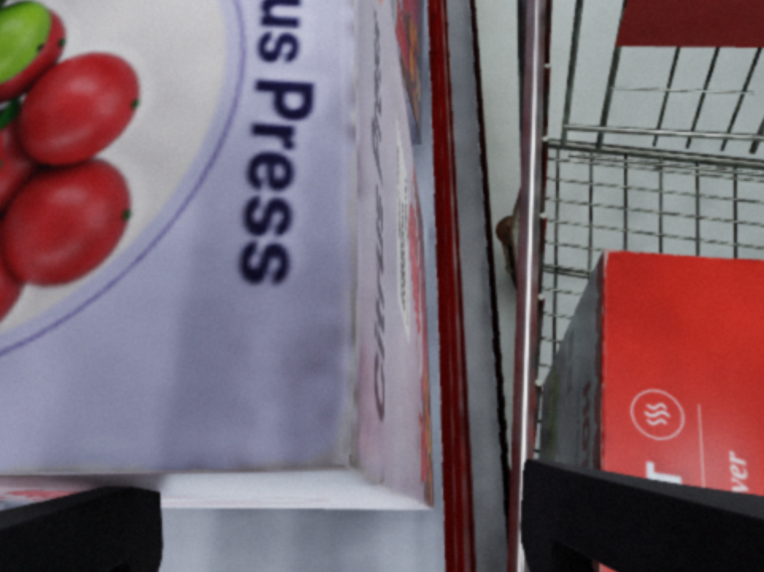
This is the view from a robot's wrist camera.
Identify whether the spot at <610, 386> is left or right of the gripper in the image.
=> Right.
Sideways move to line up with the spot at <674, 364>, please. (Unit: metres)
=> 0.142 m right.
Is the target, the spot at <423, 119>, left or right of where the fingers are?
=> Right.
What vertical correction in the tool frame aligns the tool tip with the spot at <423, 119>, in metres?
=> 0.081 m up.
Question for the scene: gripper goes 0.077 m ahead in its facing direction — is the spot at <674, 364> still beyond it? Write 1 for yes and 0 for no.
=> 1
